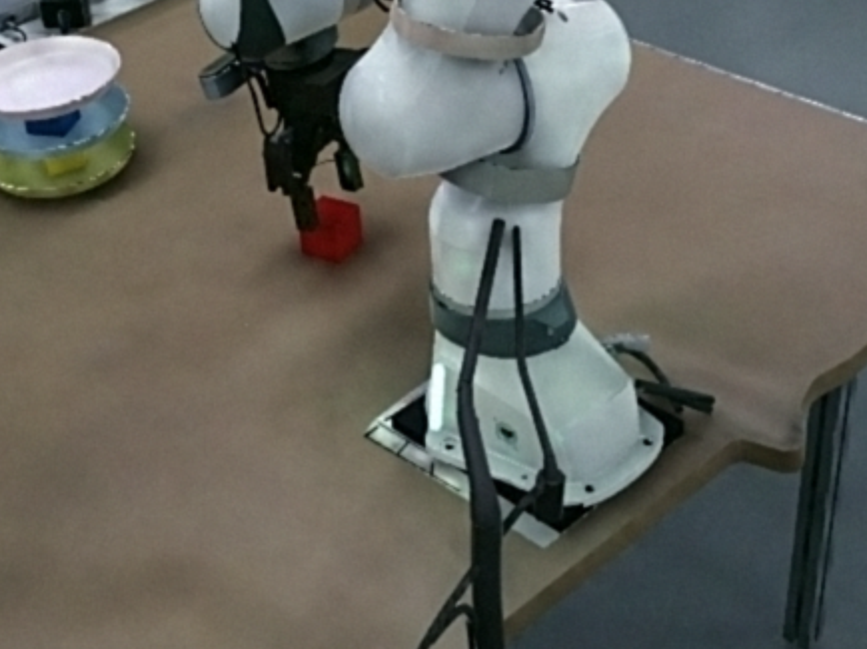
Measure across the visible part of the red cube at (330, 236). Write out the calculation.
Physical size ≈ 6.7 cm
Edges: (325, 259), (340, 199)
Size in pixels = √((340 − 325)² + (259 − 199)²) = 62 px
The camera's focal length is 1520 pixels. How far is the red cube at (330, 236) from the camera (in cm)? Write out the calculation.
Distance = focal length × physical size ÷ size in pixels = 1520 × 6.7 ÷ 62 = 164.3 cm
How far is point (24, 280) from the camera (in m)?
1.659
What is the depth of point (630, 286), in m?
1.565
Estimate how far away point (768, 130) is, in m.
1.801
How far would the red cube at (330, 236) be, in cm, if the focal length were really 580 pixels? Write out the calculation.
Distance = focal length × physical size ÷ size in pixels = 580 × 6.7 ÷ 62 = 62.7 cm
